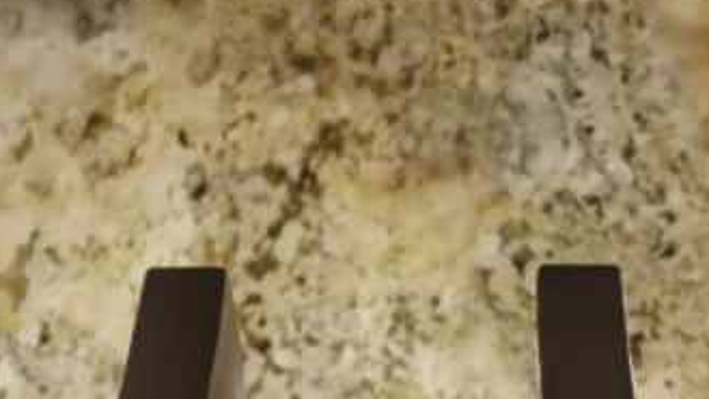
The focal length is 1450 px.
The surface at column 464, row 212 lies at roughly five hundred eighty-three millimetres from the camera.
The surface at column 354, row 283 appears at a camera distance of five hundred eighty-four millimetres.
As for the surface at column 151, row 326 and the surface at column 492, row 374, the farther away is the surface at column 492, row 374.
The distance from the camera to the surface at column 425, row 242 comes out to five hundred eighty-three millimetres.
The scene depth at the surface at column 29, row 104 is six hundred thirty-three millimetres.
